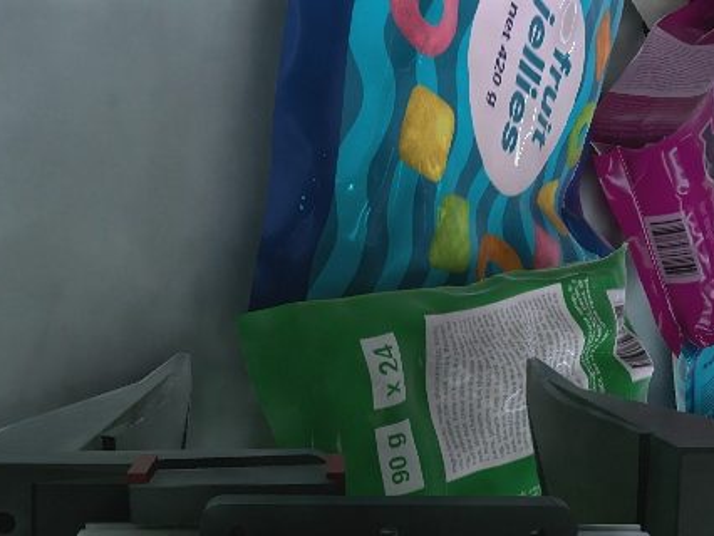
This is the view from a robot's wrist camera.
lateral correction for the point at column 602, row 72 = right: 10.0 cm
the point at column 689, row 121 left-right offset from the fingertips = right: 15.6 cm
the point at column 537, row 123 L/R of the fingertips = right
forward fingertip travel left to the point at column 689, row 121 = 16.1 cm
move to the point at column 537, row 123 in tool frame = right: 6.4 cm, then up: 8.1 cm, then forward: 7.6 cm
